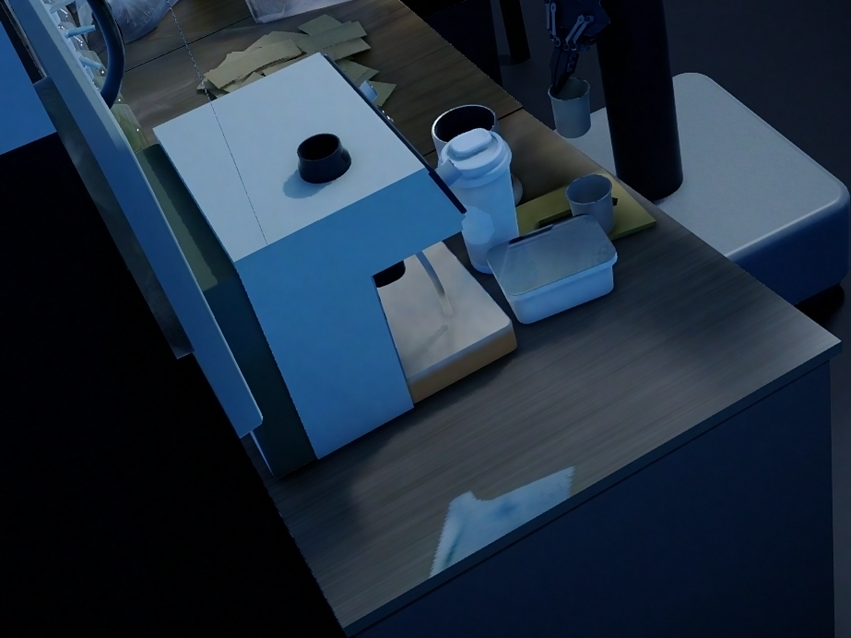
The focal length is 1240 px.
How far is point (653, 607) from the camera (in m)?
1.511
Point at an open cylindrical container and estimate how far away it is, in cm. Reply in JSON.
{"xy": [570, 124], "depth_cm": 162.4}
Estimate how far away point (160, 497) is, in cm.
243.7
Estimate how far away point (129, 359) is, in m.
2.761
